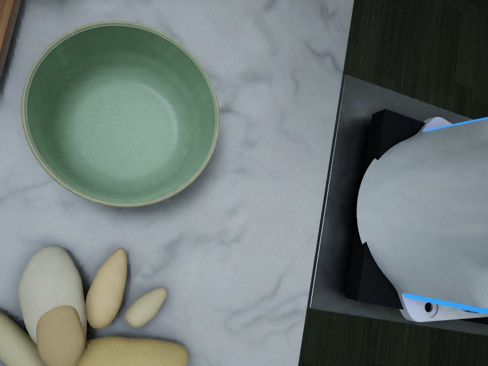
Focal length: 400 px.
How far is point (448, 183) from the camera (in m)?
0.271
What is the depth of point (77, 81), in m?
0.274
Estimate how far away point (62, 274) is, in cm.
24.7
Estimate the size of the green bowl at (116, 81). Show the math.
Actual size ≈ 11.6 cm
Opposite edges: (30, 69), (210, 158)
Size in pixels = √((210 − 30)² + (158 − 69)²) = 201 px
